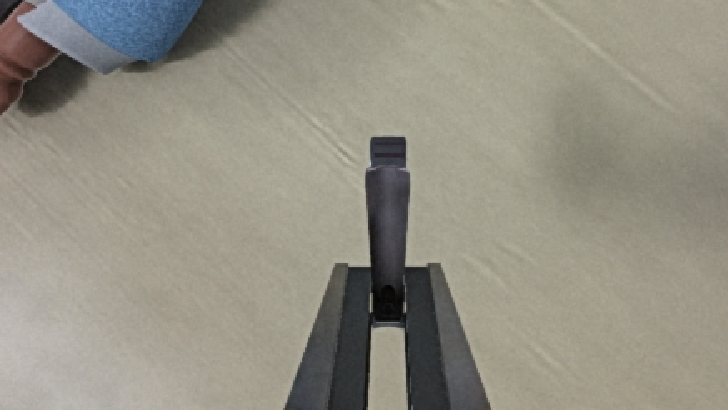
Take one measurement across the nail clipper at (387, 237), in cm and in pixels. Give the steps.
True size ≈ 6.2 cm
Opposite edges: (387, 137), (387, 326)
Size in the image = 326 - 137 = 189 px
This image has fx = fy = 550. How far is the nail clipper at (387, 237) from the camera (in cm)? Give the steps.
Depth = focal length · true size / size in the image = 550 · 6.2 / 189 = 18.0 cm
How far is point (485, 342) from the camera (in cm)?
30.4
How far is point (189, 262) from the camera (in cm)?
31.0
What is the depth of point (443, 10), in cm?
34.1
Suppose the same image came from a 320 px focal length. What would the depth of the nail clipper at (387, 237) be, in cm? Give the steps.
Depth = focal length · true size / size in the image = 320 · 6.2 / 189 = 10.5 cm
